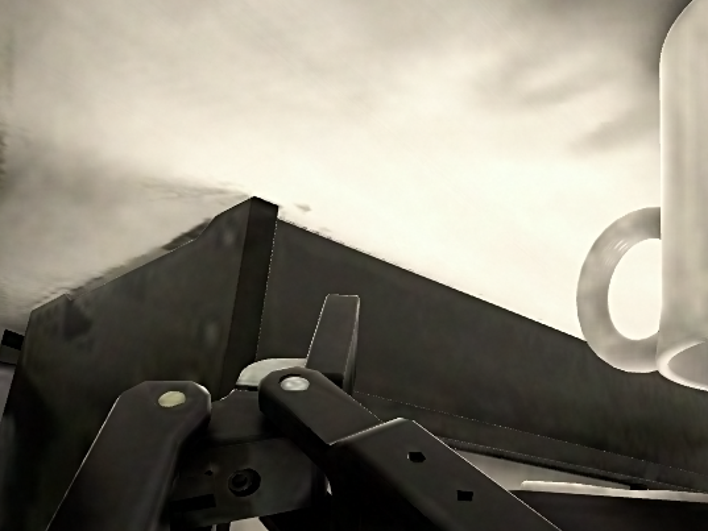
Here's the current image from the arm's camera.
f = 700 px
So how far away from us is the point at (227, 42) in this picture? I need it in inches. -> It's roughly 7.6 in from the lens.
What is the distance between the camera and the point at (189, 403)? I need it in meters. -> 0.107 m, roughly.
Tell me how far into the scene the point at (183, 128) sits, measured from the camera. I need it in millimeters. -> Somewhere near 239 mm.
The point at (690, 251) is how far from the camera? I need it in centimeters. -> Estimated at 13.4 cm.
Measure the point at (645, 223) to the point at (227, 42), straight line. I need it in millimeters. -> I get 122 mm.
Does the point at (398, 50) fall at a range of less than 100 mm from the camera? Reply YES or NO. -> NO
